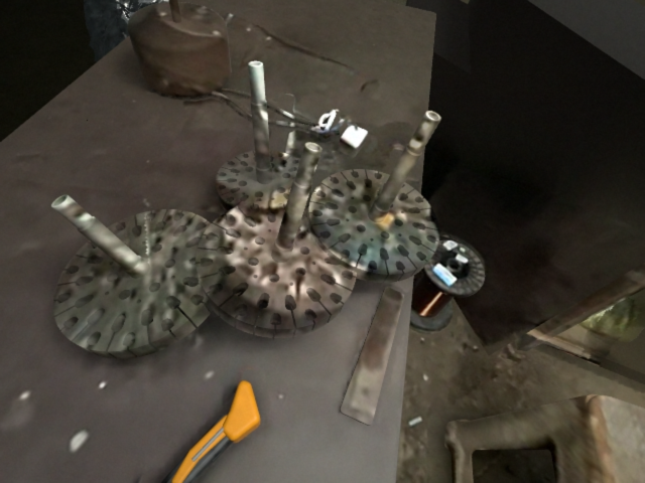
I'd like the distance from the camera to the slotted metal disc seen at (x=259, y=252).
About 27.8 cm.
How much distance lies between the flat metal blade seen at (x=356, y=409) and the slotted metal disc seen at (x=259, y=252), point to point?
About 14.0 cm.
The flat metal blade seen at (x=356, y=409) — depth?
About 26.3 cm.
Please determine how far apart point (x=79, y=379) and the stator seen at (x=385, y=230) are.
About 26.1 cm.
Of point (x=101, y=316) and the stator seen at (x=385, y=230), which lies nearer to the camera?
Point (x=101, y=316).
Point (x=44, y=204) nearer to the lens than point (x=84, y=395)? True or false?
False.
